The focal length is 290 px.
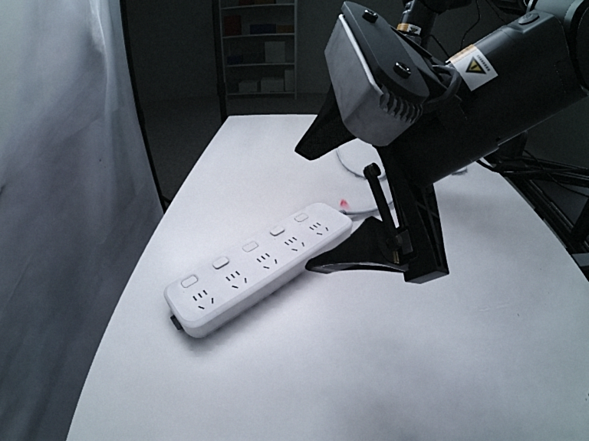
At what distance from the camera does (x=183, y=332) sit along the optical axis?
0.275 meters

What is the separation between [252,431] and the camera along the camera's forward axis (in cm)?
19.8

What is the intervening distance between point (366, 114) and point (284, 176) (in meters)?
0.445

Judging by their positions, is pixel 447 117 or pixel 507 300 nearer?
pixel 447 117

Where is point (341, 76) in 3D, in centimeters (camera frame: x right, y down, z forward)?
(1.8, -5.6, 10.4)

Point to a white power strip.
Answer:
(212, 286)

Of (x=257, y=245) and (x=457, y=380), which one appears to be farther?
(x=257, y=245)

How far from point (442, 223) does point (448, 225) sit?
1.1cm

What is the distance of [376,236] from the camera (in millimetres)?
140

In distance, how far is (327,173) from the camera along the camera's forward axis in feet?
1.772

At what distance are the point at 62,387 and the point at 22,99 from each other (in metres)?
0.610

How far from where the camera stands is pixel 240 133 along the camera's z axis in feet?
2.343

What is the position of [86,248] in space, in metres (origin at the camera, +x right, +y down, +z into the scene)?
(-0.519, 0.070, 0.595)

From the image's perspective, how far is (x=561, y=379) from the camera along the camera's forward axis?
0.633 feet

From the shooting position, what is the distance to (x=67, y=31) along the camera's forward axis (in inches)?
12.62

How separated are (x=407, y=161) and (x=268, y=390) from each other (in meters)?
0.219

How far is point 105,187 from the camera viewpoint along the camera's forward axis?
2.203 feet

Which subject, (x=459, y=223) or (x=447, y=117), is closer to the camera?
(x=447, y=117)
